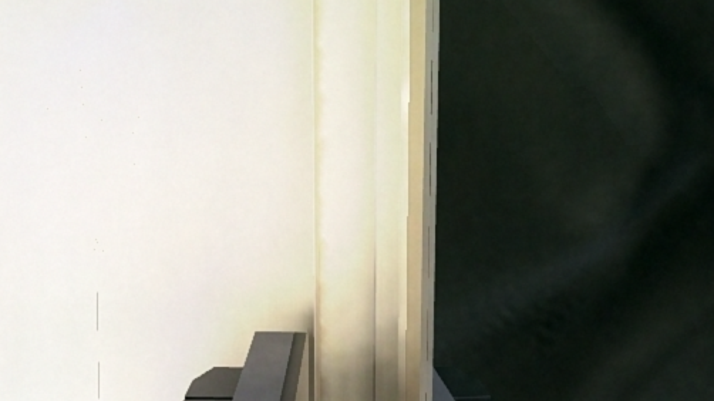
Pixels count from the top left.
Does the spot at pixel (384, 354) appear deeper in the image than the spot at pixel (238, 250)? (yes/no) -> no
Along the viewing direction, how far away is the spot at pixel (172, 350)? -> 0.149 meters
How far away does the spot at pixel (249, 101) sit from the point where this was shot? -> 0.138 meters
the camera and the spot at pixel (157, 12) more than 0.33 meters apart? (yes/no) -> no
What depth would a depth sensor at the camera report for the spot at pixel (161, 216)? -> 0.146 meters
